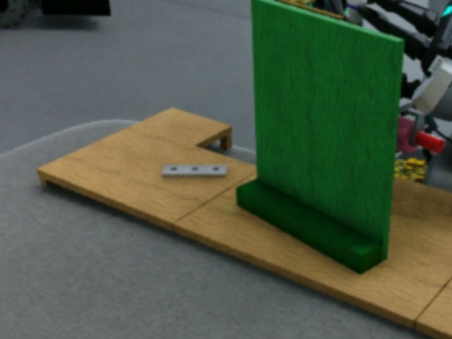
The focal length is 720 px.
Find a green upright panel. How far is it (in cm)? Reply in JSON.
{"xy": [346, 199], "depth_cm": 74.8}
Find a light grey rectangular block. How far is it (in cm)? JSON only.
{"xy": [174, 170], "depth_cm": 89.3}
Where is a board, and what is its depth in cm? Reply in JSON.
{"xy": [429, 239], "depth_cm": 78.7}
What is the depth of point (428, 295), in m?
0.702
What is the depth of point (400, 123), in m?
0.716
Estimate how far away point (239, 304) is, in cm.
71.1
